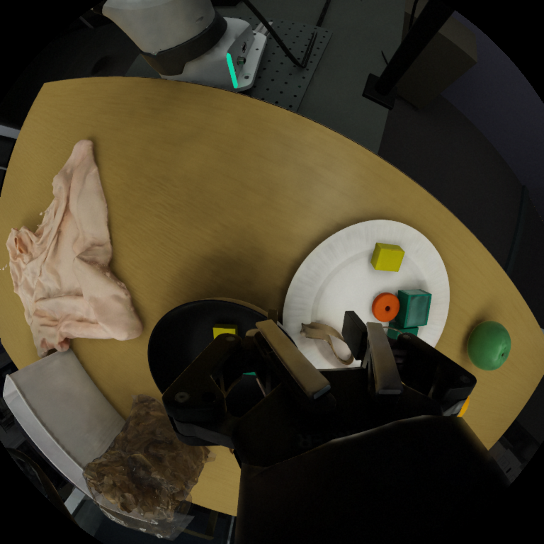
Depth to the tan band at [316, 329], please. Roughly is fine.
24 cm, roughly.
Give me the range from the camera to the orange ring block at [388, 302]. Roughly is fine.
That's 23 cm.
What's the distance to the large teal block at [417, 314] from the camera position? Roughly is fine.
Maybe 22 cm.
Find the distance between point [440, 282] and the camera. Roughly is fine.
It's roughly 22 cm from the lens.
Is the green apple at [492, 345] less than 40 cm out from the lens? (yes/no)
yes
